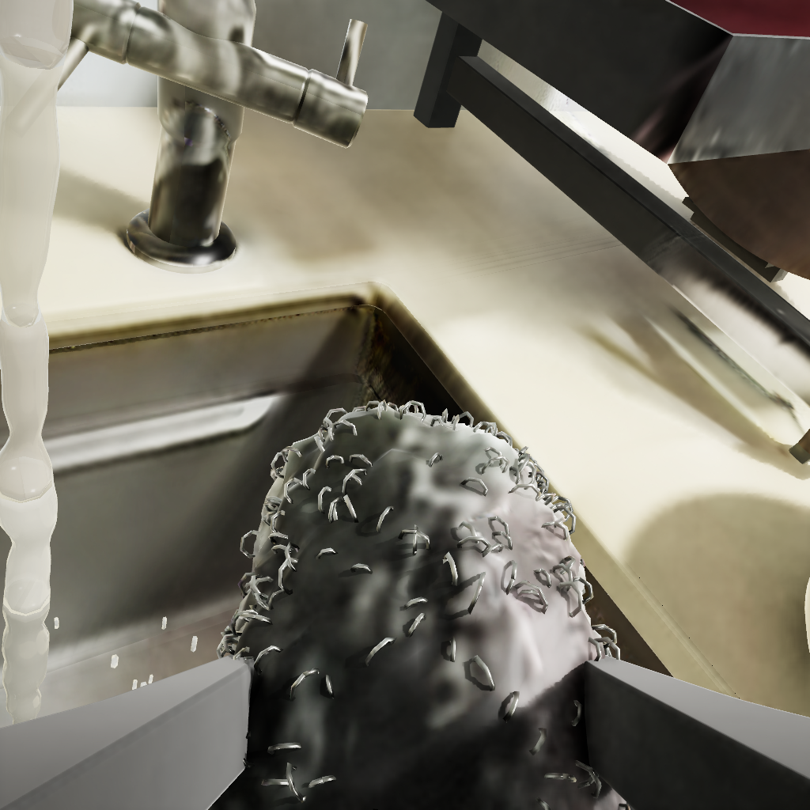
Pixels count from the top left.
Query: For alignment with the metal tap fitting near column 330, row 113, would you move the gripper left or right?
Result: Left
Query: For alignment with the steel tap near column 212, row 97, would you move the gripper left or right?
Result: Left
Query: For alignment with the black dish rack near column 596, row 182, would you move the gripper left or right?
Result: Right
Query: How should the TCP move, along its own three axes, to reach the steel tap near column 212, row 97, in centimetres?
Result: Left 6.3 cm, then up 9.8 cm, then forward 18.5 cm
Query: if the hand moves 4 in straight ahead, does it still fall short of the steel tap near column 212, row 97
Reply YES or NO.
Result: YES
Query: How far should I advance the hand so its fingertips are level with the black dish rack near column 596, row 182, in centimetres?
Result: 28.7 cm
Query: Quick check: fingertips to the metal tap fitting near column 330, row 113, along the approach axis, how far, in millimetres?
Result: 181 mm
